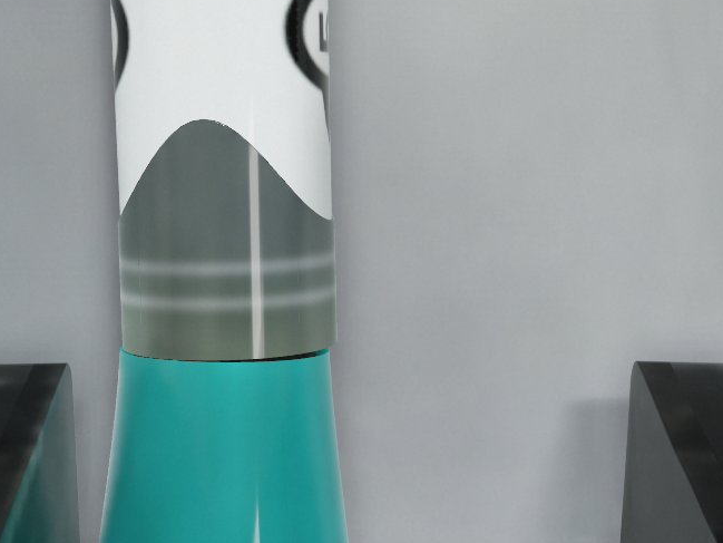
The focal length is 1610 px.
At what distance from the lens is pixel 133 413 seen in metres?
0.116

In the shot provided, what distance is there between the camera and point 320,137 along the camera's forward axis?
4.59 inches

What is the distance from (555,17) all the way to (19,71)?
43 millimetres

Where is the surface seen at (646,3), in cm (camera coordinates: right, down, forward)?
(2.3, -2.1, 12.9)

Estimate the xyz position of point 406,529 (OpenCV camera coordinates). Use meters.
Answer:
(0.004, 0.021, 0.134)

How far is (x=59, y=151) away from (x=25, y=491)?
0.130 feet

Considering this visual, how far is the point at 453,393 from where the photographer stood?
0.435 feet

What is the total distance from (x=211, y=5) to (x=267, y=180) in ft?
0.042

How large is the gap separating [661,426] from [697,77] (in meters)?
0.036

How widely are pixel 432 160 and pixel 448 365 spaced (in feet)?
0.055

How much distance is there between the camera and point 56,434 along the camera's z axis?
0.360 feet

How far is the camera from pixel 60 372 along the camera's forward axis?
0.112 metres

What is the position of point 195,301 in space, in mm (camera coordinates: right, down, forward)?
(-12, 2, 113)

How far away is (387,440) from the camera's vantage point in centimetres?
13.3

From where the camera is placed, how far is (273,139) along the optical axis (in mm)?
113

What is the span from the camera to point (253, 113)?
11.2cm

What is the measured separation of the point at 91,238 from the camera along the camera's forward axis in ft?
0.429
